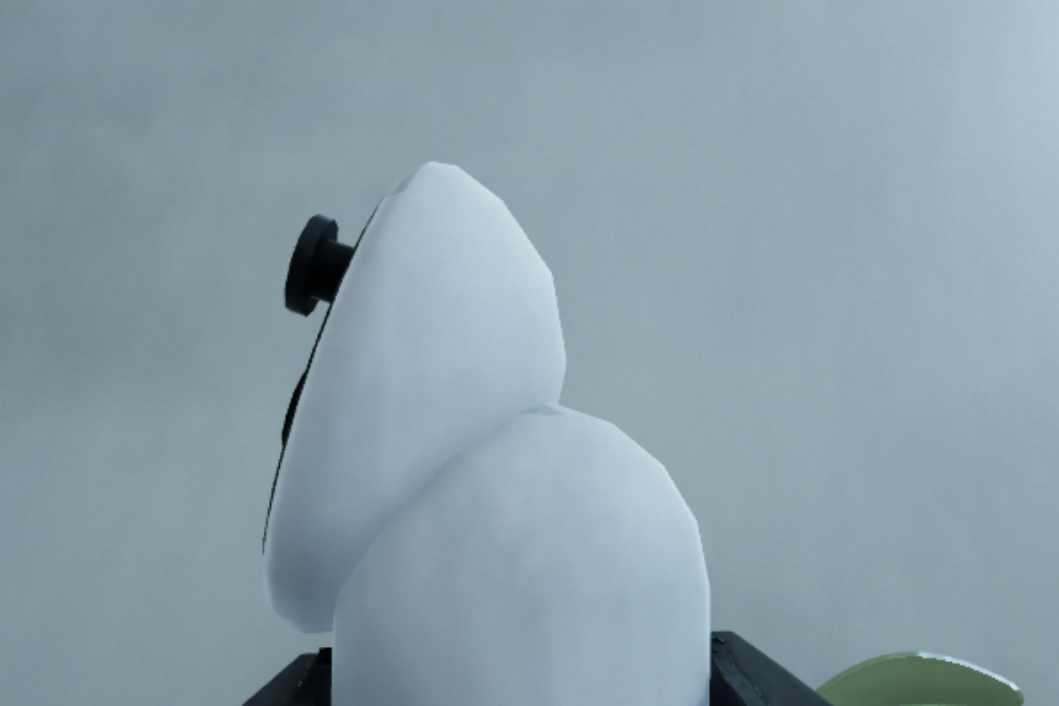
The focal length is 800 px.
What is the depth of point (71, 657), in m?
0.19
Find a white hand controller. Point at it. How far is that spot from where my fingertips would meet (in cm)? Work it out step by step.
Where the fingertips would meet: pixel (520, 686), depth ≈ 9.2 cm
White hand controller: pixel (479, 658), depth ≈ 6.7 cm
Forward = object depth − fingertip depth = 6.7 − 9.2 = -2.5 cm
Right of the fingertips ≈ -0.3 cm
Down from the fingertips ≈ -1.2 cm
Total distance = √(forward² + right² + down²) = √((-2.5)² + (-0.3)² + (-1.2)²) = 2.8 cm
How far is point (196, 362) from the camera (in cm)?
22.2
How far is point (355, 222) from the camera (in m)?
0.24
